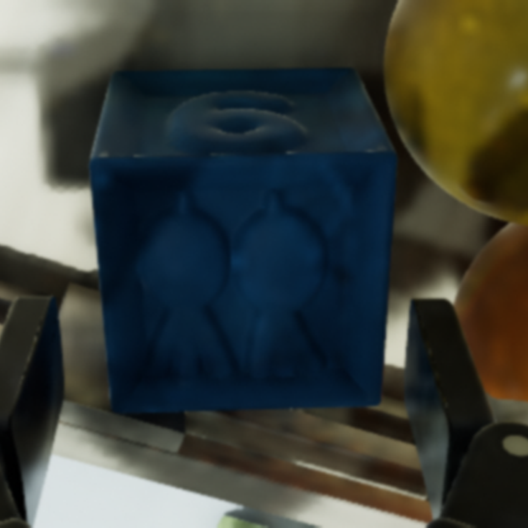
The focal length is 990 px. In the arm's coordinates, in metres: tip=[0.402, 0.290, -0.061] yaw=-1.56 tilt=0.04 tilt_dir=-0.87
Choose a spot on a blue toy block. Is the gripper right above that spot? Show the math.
Blue toy block: pixel (220, 202)
Spot straight below the gripper: (228, 296)
Offset right in the picture ~ -0.002 m
Offset up in the picture ~ 0.019 m
Picture right, in the arm's axes = (cos(yaw), sin(yaw)) = (cos(-1.56), sin(-1.56)) = (0.011, -1.000)
Picture up, in the arm's axes = (-sin(yaw), cos(yaw)) = (1.000, 0.011)
Move = offset right * picture right + offset up * picture up = -0.002 * (0.011, -1.000) + 0.019 * (1.000, 0.011) = (0.019, 0.002) m
New position = tip + move = (0.402, 0.290) + (0.019, 0.002) = (0.421, 0.292) m
Distance to move = sqrt(0.019**2 + 0.002**2) = 0.019 m
Lined up (within 0.02 m)? 0.019 < 0.02, so yes
